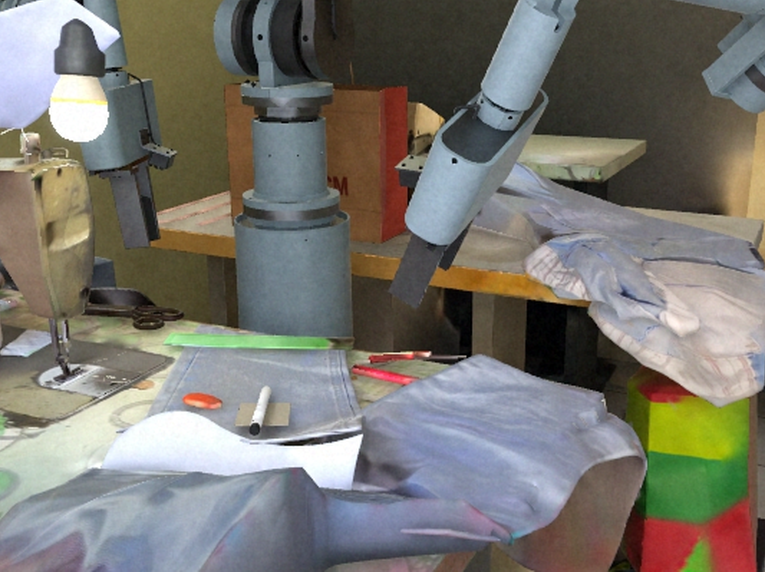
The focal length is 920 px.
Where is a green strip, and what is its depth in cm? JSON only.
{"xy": [339, 344], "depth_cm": 102.7}
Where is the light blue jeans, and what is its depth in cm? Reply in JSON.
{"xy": [681, 286], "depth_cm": 125.0}
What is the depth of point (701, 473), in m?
1.393
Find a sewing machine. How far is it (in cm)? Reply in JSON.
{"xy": [43, 255], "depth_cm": 87.7}
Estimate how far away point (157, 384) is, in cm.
94.6
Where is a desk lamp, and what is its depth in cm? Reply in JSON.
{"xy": [56, 49], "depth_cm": 78.1}
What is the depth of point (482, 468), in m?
0.772
